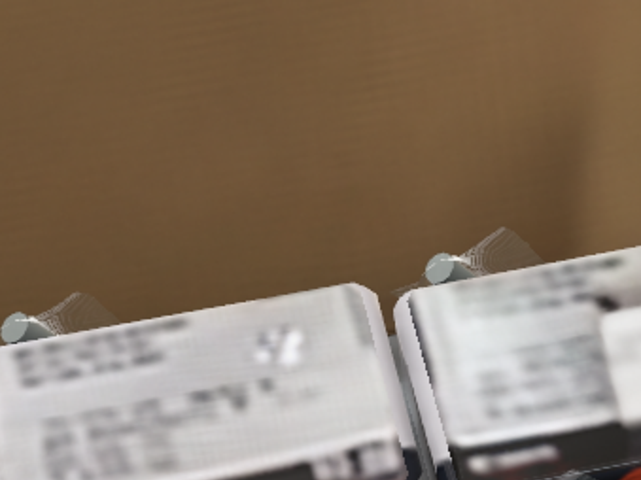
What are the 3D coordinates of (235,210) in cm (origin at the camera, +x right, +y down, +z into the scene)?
(-1.2, -0.4, 62.8)

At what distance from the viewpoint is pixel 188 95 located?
629 millimetres

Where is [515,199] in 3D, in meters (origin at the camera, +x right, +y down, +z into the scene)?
(0.027, -0.006, 0.631)

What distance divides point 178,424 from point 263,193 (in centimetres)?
9.4

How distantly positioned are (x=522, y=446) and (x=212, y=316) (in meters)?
0.041

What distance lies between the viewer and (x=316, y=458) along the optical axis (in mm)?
536

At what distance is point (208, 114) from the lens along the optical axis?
62.9cm

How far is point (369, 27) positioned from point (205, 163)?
1.15 inches

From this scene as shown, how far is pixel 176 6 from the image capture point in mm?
630

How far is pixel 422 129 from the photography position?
631 mm

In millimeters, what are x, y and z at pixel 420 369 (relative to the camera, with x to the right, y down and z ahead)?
(12, 15, 543)

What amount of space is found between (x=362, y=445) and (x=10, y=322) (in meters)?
0.046

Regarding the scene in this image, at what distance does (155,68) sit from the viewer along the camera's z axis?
2.063 ft

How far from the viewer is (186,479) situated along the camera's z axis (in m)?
0.535

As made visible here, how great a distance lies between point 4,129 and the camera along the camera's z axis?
62.6cm

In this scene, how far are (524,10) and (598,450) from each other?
11.3 centimetres

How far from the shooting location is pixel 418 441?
548 mm

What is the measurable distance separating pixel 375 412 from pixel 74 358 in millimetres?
36
